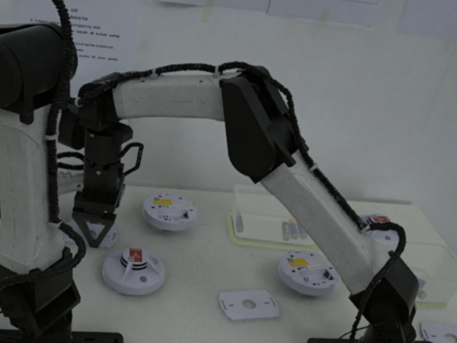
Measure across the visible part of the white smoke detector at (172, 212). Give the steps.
True size ≈ 9.7 cm
Opposite edges: (142, 212), (197, 212)
Size in pixels = 197 - 142 = 55 px
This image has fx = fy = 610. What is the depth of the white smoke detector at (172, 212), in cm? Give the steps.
Distance = focal length * true size / size in pixels = 610 * 9.7 / 55 = 107.6 cm
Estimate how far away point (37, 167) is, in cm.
61.7
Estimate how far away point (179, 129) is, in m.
1.164
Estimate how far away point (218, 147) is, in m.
1.196
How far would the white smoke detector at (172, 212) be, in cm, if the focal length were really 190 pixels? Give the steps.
Distance = focal length * true size / size in pixels = 190 * 9.7 / 55 = 33.5 cm
